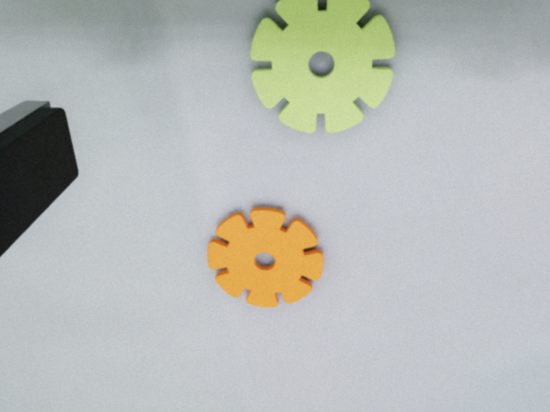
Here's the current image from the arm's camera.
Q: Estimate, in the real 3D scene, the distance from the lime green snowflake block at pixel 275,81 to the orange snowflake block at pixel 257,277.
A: 56 millimetres
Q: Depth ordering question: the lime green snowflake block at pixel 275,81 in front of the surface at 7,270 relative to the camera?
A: Yes
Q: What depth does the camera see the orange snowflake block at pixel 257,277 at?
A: 138 millimetres
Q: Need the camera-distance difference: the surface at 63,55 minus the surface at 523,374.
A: -33 millimetres
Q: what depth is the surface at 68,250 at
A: 144 millimetres
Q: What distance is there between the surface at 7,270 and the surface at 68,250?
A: 23 millimetres
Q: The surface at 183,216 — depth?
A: 134 millimetres
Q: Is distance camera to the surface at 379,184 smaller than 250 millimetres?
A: Yes
